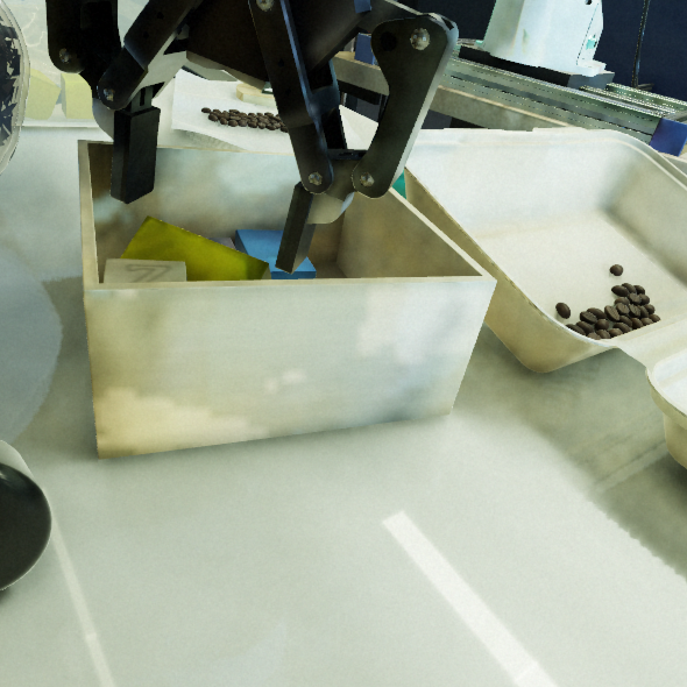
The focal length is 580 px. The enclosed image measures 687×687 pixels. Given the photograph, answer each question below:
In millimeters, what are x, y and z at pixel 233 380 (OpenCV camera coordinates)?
(-35, 12, 185)

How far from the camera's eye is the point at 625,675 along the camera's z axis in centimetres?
15.5

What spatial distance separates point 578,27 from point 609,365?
26.48 inches

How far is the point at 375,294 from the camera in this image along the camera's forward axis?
185mm

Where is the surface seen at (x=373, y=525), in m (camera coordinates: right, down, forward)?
(0.009, 0.058, 0.183)

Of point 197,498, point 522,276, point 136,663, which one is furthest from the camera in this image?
point 522,276

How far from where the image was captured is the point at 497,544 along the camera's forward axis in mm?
185

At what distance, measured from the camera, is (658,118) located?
703mm

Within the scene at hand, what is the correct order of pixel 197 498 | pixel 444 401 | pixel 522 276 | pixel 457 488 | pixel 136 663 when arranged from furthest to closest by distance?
pixel 522 276, pixel 444 401, pixel 457 488, pixel 197 498, pixel 136 663

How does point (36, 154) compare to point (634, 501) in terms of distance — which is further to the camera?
point (36, 154)

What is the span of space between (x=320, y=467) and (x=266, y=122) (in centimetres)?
42.5

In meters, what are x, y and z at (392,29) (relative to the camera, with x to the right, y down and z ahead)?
(0.015, -0.096, 0.178)

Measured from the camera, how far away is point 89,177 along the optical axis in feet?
0.71

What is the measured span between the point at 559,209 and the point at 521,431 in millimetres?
221

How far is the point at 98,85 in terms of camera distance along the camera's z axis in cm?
21.7

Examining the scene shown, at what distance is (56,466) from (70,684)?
0.07 m

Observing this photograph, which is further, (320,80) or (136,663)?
(320,80)

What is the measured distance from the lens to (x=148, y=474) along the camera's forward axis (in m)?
0.18

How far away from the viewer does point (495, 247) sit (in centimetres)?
33.6

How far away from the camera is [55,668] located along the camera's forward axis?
133mm

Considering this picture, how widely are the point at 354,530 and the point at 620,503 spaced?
0.335 feet

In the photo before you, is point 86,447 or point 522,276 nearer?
point 86,447

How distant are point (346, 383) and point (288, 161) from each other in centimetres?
13.2
